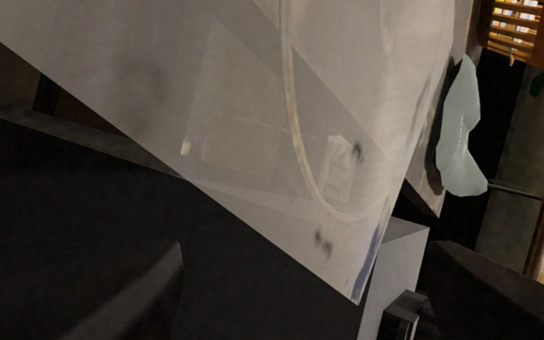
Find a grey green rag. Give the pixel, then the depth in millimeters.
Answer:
[463,89], 204 millimeters

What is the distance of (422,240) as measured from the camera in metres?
0.274

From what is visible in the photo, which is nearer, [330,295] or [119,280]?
[119,280]

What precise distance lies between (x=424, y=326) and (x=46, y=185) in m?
0.257

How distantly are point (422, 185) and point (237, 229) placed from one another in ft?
0.339

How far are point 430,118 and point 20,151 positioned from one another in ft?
0.946

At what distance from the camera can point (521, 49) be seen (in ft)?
0.799

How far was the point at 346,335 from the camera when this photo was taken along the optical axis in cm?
17.7

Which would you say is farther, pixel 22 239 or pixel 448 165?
pixel 22 239

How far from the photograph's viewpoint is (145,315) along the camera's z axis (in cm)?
6.5

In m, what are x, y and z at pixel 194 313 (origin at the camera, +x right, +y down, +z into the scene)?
(-0.039, 0.074, 0.219)

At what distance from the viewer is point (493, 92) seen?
28.10 inches

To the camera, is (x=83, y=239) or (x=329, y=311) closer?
(x=329, y=311)

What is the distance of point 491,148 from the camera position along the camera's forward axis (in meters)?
0.716

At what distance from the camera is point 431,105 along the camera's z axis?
19.3 cm

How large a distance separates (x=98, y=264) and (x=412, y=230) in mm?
193

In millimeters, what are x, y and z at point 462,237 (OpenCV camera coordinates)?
(355, 123, 738)

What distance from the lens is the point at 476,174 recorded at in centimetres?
26.2
